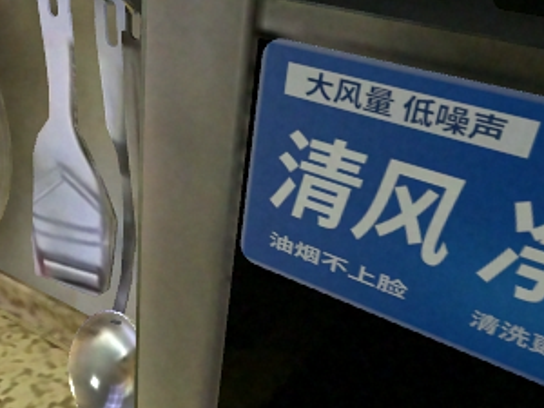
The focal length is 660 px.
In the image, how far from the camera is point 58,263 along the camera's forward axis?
0.407m

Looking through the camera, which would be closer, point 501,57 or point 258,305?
point 501,57

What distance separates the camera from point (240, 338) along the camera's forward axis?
23.5 centimetres

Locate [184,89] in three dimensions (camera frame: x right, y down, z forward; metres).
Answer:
(-0.028, -0.036, 0.209)

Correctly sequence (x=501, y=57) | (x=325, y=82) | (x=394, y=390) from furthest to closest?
(x=394, y=390), (x=325, y=82), (x=501, y=57)

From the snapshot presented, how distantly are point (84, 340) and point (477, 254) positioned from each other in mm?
285

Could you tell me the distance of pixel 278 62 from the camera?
0.616ft

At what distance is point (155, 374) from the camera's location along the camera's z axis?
0.882 ft

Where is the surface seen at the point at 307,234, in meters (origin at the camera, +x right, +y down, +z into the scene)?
(0.010, 0.010, 0.204)

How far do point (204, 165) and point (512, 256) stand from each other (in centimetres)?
9.4

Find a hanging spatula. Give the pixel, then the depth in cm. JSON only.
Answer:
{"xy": [77, 249], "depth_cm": 39.9}

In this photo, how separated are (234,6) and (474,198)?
0.270ft

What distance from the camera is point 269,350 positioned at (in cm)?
23.0

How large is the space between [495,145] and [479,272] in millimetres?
34

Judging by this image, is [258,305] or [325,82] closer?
[325,82]

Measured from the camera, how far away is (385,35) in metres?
0.173

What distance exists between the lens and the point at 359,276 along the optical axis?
20.0 cm

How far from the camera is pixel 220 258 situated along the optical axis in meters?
0.227
